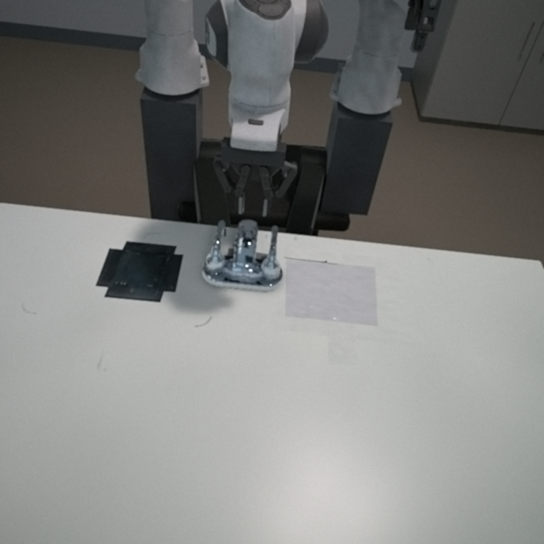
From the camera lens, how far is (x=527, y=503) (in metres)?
0.742

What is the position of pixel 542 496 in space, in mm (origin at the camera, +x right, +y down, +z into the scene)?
(369, 305, 750)

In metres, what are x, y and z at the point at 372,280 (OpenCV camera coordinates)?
(0.184, 0.016, 1.004)

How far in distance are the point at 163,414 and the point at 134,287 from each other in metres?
0.250

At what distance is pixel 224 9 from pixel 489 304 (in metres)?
0.661

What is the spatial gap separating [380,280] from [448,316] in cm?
13.5

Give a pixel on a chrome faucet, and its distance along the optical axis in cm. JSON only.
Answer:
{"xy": [234, 269], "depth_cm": 95.7}

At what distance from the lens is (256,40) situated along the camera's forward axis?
698 millimetres

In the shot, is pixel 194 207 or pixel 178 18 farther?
pixel 194 207

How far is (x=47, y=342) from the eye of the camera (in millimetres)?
852

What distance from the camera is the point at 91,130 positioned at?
2.531 metres

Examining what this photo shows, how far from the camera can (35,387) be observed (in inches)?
31.38

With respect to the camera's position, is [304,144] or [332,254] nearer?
[332,254]

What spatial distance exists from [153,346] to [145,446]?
0.167 m

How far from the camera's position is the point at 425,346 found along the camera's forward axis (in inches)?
35.86

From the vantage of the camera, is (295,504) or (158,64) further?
(158,64)

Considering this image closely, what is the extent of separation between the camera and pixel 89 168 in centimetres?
233.8

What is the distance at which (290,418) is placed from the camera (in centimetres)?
79.7
